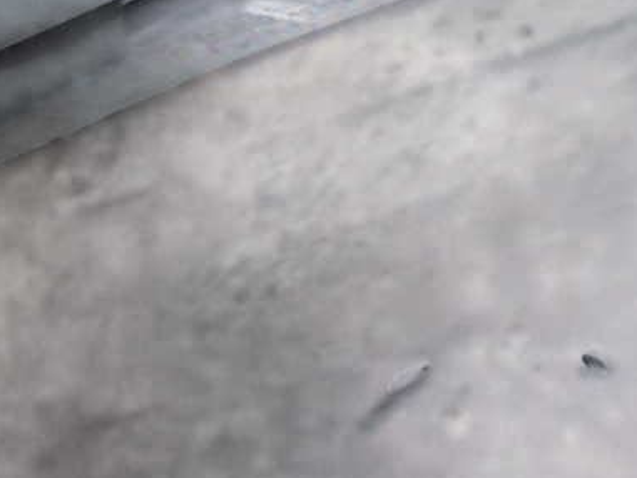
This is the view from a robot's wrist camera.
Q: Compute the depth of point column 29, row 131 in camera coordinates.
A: 114.7 centimeters
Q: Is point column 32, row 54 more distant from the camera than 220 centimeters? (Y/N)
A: N
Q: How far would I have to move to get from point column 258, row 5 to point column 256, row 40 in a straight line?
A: 7.3 centimeters
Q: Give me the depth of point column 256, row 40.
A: 107.3 centimeters
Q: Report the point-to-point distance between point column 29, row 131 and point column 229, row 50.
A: 24.6 centimeters
